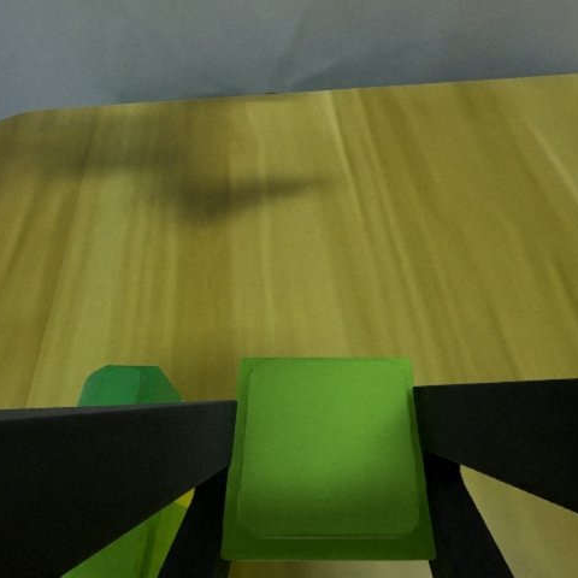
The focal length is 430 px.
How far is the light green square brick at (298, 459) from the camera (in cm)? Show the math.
True size: about 3.1 cm
Edges: (231, 459), (422, 459)
Apparent size = 422 - 231 = 191 px
Distance = focal length * true size / apparent size = 430 * 3.1 / 191 = 7.0 cm
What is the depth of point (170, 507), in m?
0.141
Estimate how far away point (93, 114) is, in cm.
31.8
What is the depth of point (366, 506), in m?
0.061
